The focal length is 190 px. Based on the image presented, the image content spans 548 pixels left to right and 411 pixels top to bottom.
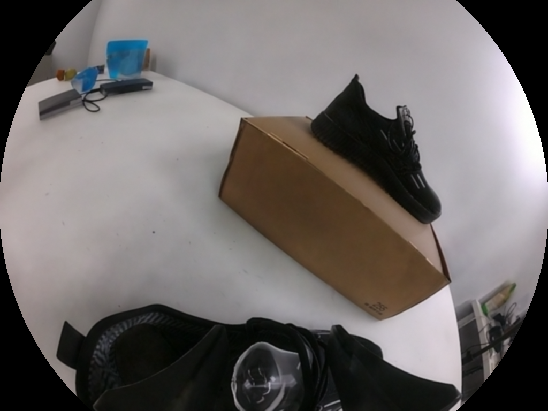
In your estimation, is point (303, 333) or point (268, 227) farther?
point (268, 227)

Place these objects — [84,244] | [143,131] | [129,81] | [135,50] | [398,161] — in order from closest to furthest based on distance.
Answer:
[84,244] < [398,161] < [143,131] < [129,81] < [135,50]

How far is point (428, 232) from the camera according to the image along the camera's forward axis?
22.5 cm

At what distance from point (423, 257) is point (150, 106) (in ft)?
2.18

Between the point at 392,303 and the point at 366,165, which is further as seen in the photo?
the point at 366,165

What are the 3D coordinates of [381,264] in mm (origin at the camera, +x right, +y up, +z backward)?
(120, -66, -180)

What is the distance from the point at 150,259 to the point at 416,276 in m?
0.29

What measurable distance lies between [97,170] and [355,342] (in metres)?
0.35

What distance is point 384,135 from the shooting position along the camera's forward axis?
217 millimetres

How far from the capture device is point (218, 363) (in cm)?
6.2

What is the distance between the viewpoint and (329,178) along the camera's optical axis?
6.92 inches

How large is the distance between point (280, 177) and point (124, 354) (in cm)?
21.5

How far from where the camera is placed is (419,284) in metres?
0.16

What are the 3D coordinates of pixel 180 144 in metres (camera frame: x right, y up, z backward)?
(-0.186, 0.121, -0.331)

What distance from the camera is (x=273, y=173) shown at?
0.21 metres

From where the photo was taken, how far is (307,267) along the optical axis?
0.24 metres

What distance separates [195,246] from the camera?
0.660 feet
